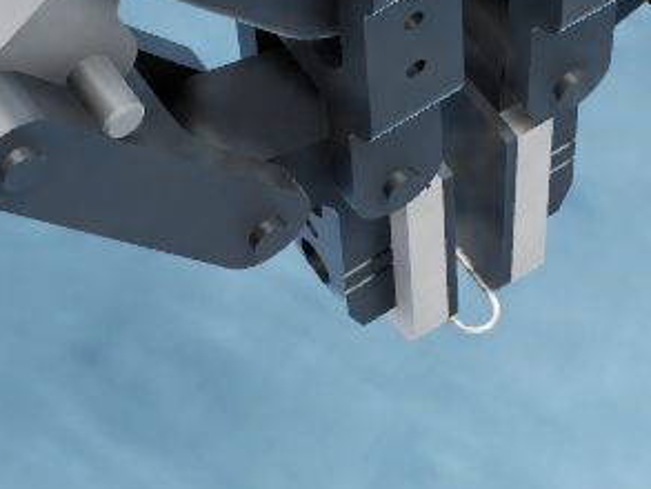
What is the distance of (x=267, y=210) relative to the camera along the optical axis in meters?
0.37

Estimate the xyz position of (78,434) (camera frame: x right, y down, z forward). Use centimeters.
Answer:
(-3.6, 2.8, 48.5)

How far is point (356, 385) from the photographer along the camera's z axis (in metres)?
0.49

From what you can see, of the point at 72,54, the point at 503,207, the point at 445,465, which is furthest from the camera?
the point at 445,465

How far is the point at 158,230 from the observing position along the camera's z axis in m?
0.36

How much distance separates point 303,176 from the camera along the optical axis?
37.7 centimetres

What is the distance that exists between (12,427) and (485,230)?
10.1 cm

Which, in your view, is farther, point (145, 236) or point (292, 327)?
point (292, 327)

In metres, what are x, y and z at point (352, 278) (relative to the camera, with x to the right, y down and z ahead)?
(0.003, 0.004, 0.403)

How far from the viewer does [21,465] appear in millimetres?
483

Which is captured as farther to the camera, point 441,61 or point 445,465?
point 445,465

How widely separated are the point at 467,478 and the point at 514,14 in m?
0.12

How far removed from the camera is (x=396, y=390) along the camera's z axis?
0.49 m

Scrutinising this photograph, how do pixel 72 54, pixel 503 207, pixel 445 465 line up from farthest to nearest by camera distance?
pixel 445 465 → pixel 503 207 → pixel 72 54

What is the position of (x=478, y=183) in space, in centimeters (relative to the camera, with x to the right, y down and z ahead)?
(1.9, -0.7, 40.7)

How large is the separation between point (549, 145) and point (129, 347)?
112 mm

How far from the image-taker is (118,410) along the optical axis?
486mm

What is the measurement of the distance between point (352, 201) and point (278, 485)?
10.8cm

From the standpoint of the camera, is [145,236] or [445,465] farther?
[445,465]

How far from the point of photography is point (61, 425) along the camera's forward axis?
486 millimetres

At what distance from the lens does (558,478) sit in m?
0.48

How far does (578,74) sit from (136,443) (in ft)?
0.41

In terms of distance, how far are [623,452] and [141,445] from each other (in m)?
0.07
